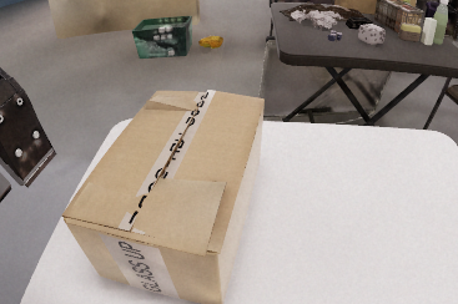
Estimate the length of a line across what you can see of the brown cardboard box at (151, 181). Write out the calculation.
Real span ~ 15.7 cm
Edges: (94, 167), (248, 205)
Span in the image = sqrt((248 - 94)**2 + (205 - 167)**2) = 159 px
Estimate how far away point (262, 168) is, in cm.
44.0
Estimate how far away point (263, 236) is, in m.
0.355
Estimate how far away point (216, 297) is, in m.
0.272
